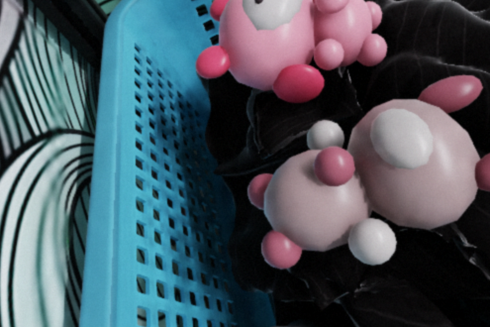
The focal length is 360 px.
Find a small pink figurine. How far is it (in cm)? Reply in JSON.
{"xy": [279, 36], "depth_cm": 13.8}
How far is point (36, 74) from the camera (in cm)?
22.2
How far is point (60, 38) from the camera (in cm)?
26.9
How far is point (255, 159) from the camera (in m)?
0.162
